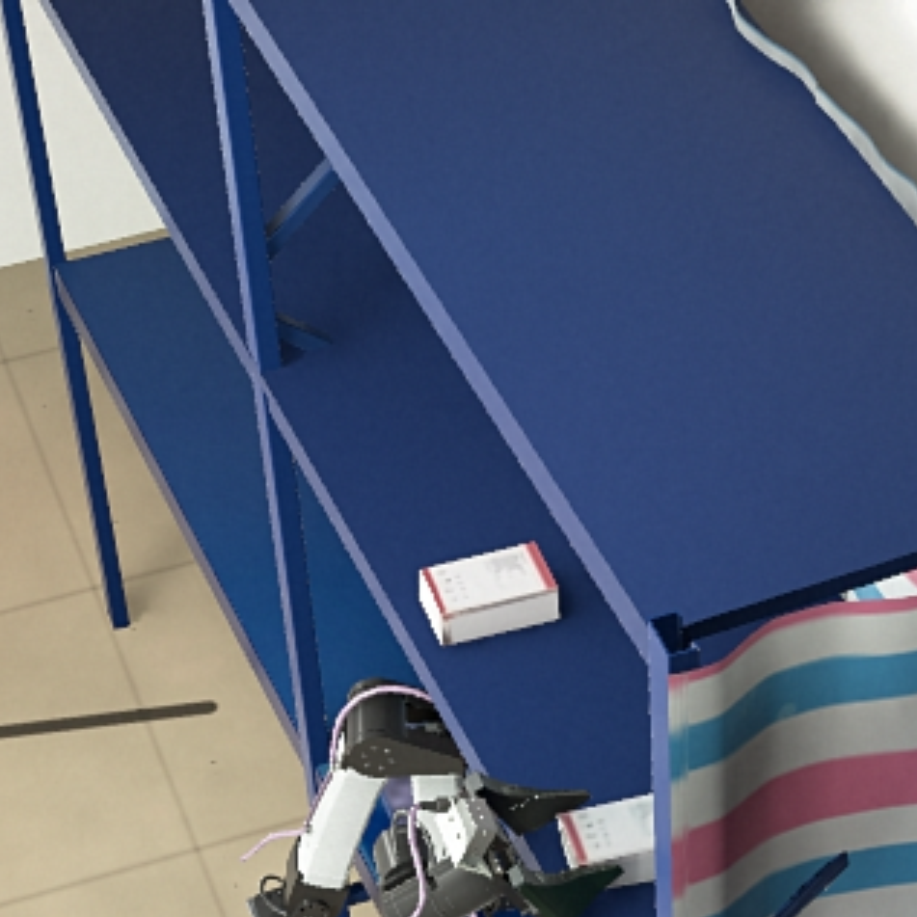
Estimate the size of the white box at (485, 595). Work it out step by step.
Real size: about 13.0 cm
Edge pixels: (427, 610), (553, 578)
Size in pixels = sqrt((553 - 427)^2 + (610 - 578)^2) = 130 px
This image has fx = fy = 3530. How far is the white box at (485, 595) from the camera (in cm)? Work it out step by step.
Distance from the camera = focal length * real size / size in pixels = 3530 * 13.0 / 130 = 353.0 cm
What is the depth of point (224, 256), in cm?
398.1
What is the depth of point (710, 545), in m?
2.806
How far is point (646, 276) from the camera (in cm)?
304.6
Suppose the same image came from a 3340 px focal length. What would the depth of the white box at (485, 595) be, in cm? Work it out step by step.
Distance from the camera = focal length * real size / size in pixels = 3340 * 13.0 / 130 = 334.0 cm
